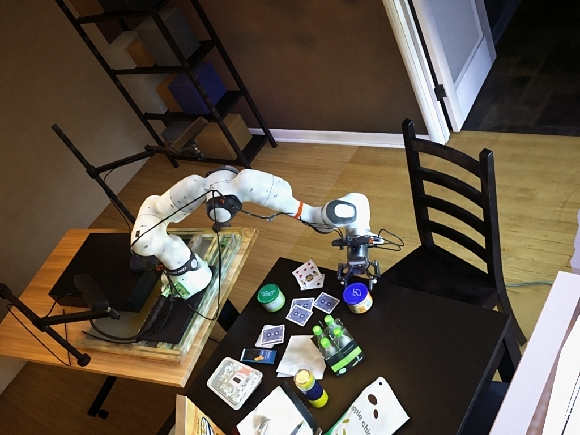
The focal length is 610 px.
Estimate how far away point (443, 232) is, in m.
2.425
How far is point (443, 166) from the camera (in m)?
3.537
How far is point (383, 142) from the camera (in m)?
3.868
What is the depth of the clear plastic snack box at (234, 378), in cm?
199.4
